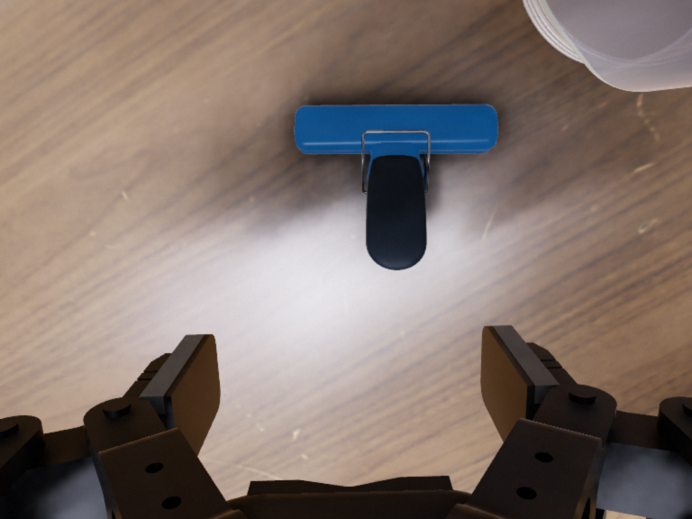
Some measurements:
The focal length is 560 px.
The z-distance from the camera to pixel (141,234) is 236 mm.
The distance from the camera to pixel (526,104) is 219 mm.
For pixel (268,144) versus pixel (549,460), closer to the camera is pixel (549,460).
